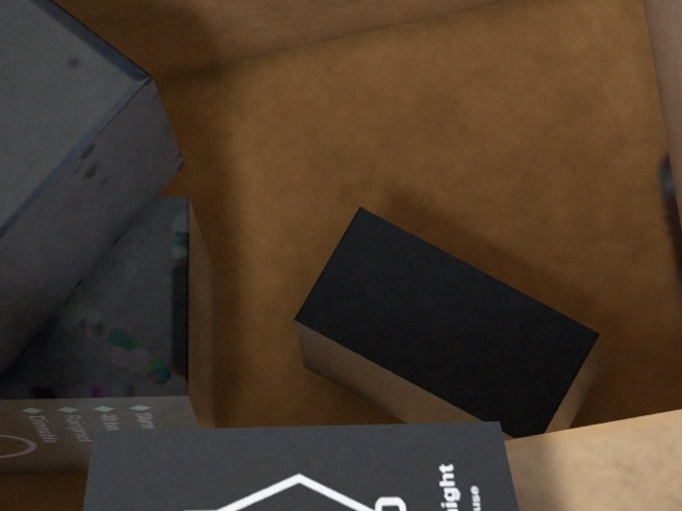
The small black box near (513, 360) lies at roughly 125 centimetres from the camera.
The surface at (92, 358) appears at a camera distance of 122 centimetres.
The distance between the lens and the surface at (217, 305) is 133 centimetres.
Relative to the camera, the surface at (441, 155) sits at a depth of 134 centimetres.
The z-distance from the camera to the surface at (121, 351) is 122 centimetres.
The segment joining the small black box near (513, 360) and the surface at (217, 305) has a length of 13 centimetres.
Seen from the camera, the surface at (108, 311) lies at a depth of 122 centimetres.
